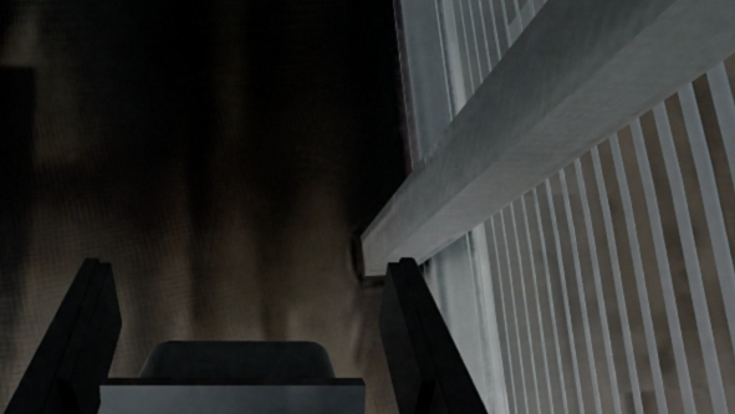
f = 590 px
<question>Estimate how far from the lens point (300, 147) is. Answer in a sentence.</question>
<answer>Point (300, 147) sits about 776 mm away.</answer>
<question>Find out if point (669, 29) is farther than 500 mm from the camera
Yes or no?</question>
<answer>No</answer>
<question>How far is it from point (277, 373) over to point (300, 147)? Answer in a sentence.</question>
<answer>My estimate is 723 mm.</answer>
